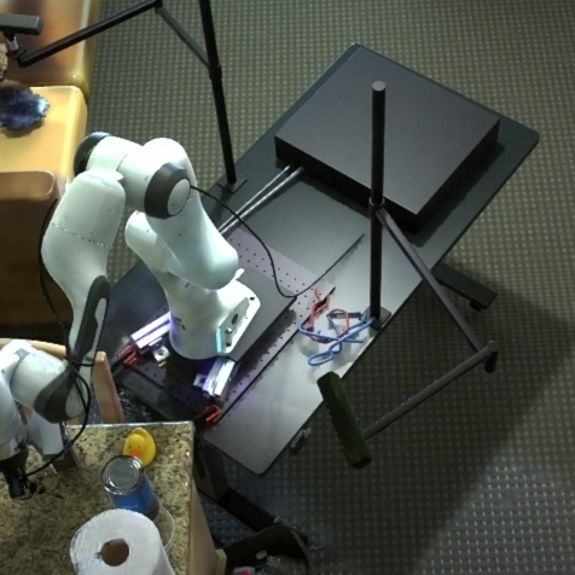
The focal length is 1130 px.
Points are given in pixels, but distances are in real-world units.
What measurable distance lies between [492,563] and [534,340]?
733 millimetres

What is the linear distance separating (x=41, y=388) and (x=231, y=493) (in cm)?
133.8

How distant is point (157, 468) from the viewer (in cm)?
222.6

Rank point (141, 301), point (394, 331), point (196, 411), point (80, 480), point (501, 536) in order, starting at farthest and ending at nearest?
point (394, 331)
point (501, 536)
point (141, 301)
point (196, 411)
point (80, 480)

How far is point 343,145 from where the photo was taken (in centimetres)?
284.3

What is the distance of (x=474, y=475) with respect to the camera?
10.489 feet

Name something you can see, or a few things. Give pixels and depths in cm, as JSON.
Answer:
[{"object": "white paper towel roll", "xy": [133, 574], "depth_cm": 181.5}]

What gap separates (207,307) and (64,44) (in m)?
0.714

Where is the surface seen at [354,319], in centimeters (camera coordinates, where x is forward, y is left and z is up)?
(266.2, -15.8, -7.6)

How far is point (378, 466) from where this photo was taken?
10.599 ft

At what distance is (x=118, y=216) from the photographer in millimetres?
1925

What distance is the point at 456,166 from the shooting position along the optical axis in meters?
2.787

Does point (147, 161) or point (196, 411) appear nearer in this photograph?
point (147, 161)

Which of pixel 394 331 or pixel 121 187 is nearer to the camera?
pixel 121 187

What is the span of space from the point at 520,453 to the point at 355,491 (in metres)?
0.487

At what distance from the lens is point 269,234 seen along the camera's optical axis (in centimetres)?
281.4

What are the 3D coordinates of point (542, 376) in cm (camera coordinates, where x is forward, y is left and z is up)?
(336.3, -76.5, -26.6)

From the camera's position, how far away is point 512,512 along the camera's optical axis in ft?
10.258
